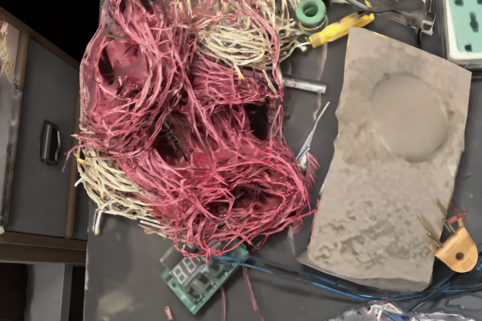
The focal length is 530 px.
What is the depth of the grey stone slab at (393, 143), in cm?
51.7
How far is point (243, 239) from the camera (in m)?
0.517
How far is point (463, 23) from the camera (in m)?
0.535
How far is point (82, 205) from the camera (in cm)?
109.5
